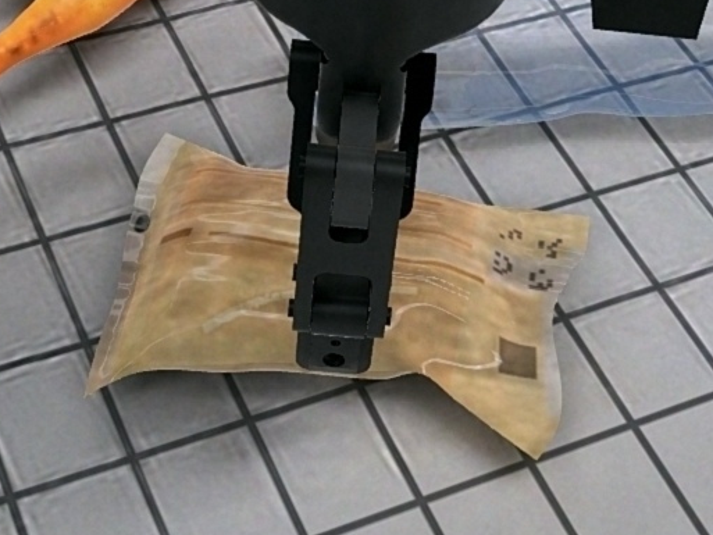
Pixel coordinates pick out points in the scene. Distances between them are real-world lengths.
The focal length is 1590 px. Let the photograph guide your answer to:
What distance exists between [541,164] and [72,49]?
18.5cm

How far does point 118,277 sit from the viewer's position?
542mm

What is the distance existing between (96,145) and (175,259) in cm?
8.7

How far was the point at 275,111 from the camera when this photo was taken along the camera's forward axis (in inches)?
23.52

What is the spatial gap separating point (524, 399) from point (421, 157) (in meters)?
0.125

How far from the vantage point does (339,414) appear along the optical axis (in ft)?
1.677

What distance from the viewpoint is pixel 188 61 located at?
0.612 metres

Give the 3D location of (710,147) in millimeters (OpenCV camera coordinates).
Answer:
(136, -46, 601)

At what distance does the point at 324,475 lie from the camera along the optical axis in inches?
19.54

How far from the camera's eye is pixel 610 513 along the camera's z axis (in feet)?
1.619

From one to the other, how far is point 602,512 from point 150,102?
23.1 cm

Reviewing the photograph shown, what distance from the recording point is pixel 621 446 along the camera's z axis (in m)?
0.510

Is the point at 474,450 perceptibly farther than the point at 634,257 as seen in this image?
No

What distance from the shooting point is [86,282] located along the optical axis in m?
0.539

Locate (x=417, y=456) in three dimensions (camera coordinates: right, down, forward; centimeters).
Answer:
(1.9, 6.0, 50.3)

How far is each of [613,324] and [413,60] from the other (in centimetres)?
16.0

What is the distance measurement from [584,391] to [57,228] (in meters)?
0.189

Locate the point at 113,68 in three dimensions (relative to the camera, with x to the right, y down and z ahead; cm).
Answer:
(-9.2, -7.6, 60.7)

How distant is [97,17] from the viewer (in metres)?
0.569
